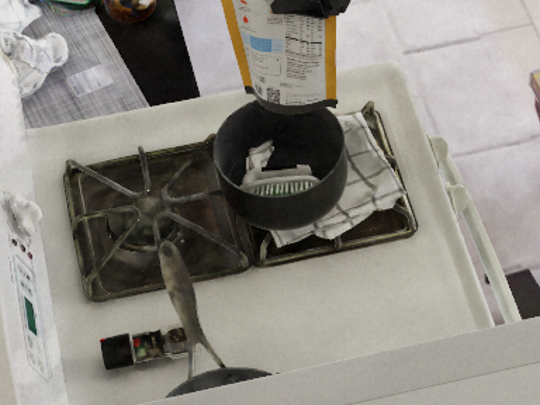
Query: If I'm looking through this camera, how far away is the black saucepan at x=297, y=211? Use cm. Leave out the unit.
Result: 183
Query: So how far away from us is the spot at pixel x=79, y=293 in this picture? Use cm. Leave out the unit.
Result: 191
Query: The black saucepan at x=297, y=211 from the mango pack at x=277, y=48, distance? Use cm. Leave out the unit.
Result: 21
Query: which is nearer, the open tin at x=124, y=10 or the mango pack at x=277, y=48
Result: mango pack
